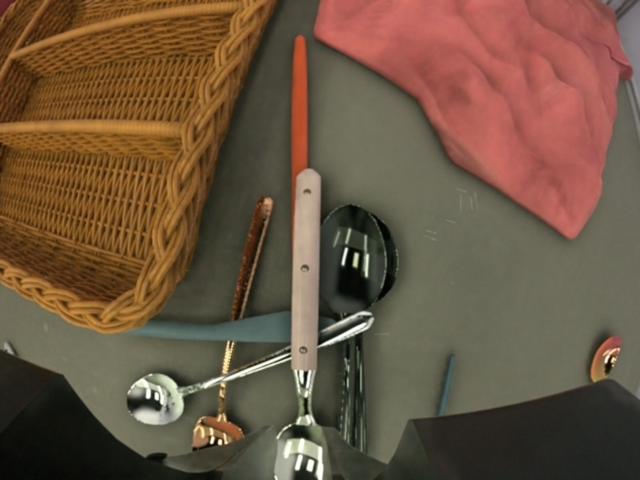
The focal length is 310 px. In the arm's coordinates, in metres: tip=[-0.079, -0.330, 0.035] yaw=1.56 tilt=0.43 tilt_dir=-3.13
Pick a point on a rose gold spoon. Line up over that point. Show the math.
Rose gold spoon: at (237, 313)
Where the gripper would land: (304, 393)
Error right in the picture ≈ -0.037 m
Error up in the picture ≈ 0.040 m
Picture right, in the arm's axes = (cos(yaw), sin(yaw)) = (cos(1.56), sin(1.56)) = (0.011, 1.000)
Picture up, in the arm's axes = (-sin(yaw), cos(yaw)) = (-1.000, 0.011)
Move = error right × picture right + error up × picture up = -0.037 × (0.011, 1.000) + 0.040 × (-1.000, 0.011) = (-0.040, -0.037) m
Target = tip + move = (-0.079, -0.330) + (-0.040, -0.037) = (-0.119, -0.367) m
Length of the move = √((-0.040)² + (-0.037)²) = 0.054 m
Lined up already (within 0.02 m)? 0.054 ≥ 0.02, so no
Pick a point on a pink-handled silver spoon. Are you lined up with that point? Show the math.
Pink-handled silver spoon: at (302, 435)
Where the gripper would land: (304, 393)
Error right in the picture ≈ -0.003 m
Error up in the picture ≈ -0.033 m
Picture right, in the arm's axes = (cos(yaw), sin(yaw)) = (cos(1.56), sin(1.56)) = (0.011, 1.000)
Picture up, in the arm's axes = (-sin(yaw), cos(yaw)) = (-1.000, 0.011)
Move = error right × picture right + error up × picture up = -0.003 × (0.011, 1.000) + (-0.033) × (-1.000, 0.011) = (0.033, -0.003) m
Target = tip + move = (-0.079, -0.330) + (0.033, -0.003) = (-0.046, -0.333) m
Length of the move = √(0.033² + (-0.003)²) = 0.033 m
Lined up (within 0.02 m)? 0.033 ≥ 0.02, so no
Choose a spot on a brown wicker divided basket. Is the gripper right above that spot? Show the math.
Brown wicker divided basket: at (110, 142)
Where the gripper would land: (304, 393)
Error right in the picture ≈ -0.126 m
Error up in the picture ≈ 0.141 m
Picture right, in the arm's axes = (cos(yaw), sin(yaw)) = (cos(1.56), sin(1.56)) = (0.011, 1.000)
Picture up, in the arm's axes = (-sin(yaw), cos(yaw)) = (-1.000, 0.011)
Move = error right × picture right + error up × picture up = -0.126 × (0.011, 1.000) + 0.141 × (-1.000, 0.011) = (-0.142, -0.124) m
Target = tip + move = (-0.079, -0.330) + (-0.142, -0.124) = (-0.221, -0.454) m
Length of the move = √((-0.142)² + (-0.124)²) = 0.189 m
Lined up (within 0.02 m)? 0.189 ≥ 0.02, so no
